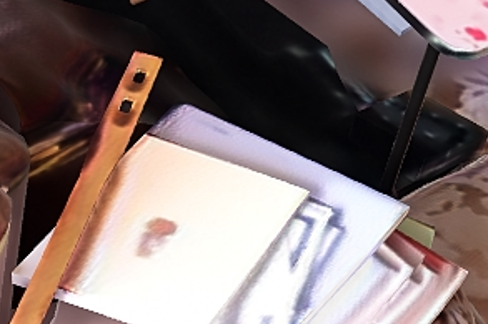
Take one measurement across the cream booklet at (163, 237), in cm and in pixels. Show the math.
Real span ≈ 14.0 cm
Endpoints: (91, 211), (254, 270)
Span in pixels = √((254 − 91)² + (270 − 211)²) = 173 px
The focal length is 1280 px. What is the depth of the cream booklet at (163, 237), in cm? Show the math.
Distance from the camera = focal length × real span / span in pixels = 1280 × 14.0 / 173 = 103.6 cm
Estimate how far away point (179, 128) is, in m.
1.11
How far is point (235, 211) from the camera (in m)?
1.01
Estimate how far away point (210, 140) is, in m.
1.10
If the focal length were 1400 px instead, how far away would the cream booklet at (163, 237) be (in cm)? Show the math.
Distance from the camera = focal length × real span / span in pixels = 1400 × 14.0 / 173 = 113.3 cm
